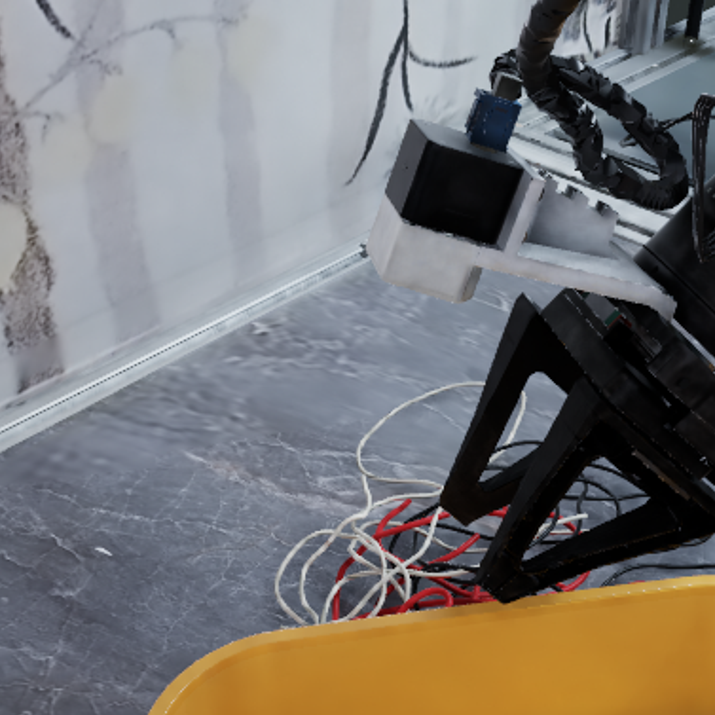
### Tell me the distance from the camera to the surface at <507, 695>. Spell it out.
Fifty centimetres.

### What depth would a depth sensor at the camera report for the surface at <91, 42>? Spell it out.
Seventy-three centimetres.

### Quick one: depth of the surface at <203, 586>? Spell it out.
Fifty-nine centimetres.

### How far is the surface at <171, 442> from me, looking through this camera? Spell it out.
Sixty-seven centimetres.

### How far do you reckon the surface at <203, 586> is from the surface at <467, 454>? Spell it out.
Sixteen centimetres.

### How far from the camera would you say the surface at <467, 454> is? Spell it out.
Forty-eight centimetres.

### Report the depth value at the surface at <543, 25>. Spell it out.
Thirty-six centimetres.

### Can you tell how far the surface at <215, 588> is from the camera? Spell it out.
Fifty-nine centimetres.

